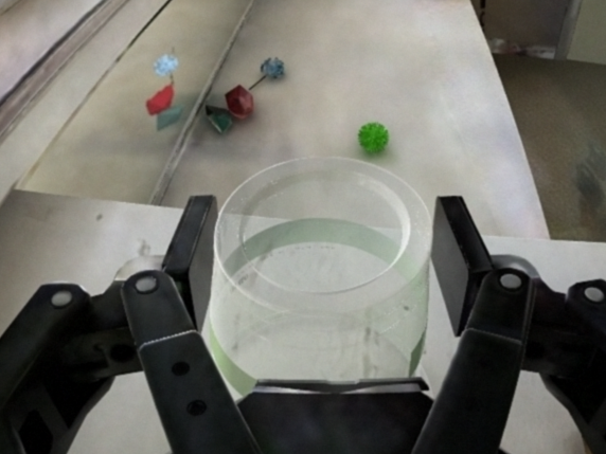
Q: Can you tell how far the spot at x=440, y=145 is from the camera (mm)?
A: about 658 mm
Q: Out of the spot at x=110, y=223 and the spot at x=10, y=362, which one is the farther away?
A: the spot at x=110, y=223
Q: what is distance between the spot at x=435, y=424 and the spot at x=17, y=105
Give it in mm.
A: about 260 mm
